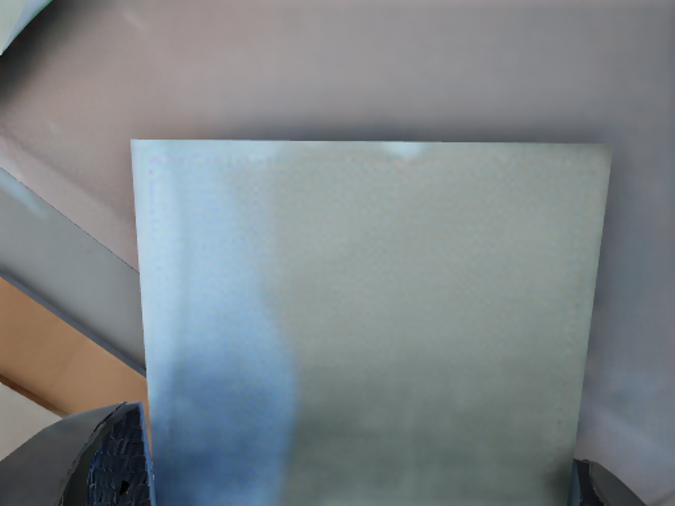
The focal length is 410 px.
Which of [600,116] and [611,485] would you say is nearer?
[611,485]

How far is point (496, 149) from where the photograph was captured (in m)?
0.080

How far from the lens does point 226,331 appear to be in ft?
0.284

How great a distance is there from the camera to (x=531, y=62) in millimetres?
101

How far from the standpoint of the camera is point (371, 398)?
88 mm

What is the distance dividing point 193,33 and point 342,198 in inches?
2.40

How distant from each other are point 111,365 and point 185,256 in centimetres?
5.6

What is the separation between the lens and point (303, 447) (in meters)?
0.090

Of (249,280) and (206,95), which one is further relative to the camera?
(206,95)

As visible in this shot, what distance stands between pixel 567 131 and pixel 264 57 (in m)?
0.078

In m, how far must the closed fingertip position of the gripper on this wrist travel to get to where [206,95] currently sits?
0.099

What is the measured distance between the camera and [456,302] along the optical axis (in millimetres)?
85

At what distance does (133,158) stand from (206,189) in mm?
15

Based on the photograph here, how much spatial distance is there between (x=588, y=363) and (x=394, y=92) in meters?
0.090

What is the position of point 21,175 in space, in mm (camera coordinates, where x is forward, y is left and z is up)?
(112, 85, 21)

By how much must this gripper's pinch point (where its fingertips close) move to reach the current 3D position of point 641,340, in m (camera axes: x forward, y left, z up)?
(0.012, -0.078, 0.027)

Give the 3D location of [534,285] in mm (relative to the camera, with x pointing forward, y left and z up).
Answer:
(84, -40, -7)

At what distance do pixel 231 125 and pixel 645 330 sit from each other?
0.124m

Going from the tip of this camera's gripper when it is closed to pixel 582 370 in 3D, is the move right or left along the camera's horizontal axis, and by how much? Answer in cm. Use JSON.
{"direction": "right", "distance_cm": 4.6}

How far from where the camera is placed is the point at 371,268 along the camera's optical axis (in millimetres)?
84

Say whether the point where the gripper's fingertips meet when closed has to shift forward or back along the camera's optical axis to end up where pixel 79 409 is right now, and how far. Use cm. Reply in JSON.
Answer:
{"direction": "forward", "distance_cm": 2.0}

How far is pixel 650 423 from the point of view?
11.7 centimetres

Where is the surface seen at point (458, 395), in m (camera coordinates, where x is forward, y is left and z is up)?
(0.088, -0.026, -0.030)

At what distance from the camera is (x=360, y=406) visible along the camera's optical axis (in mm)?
88

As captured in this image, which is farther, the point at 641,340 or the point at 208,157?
the point at 641,340
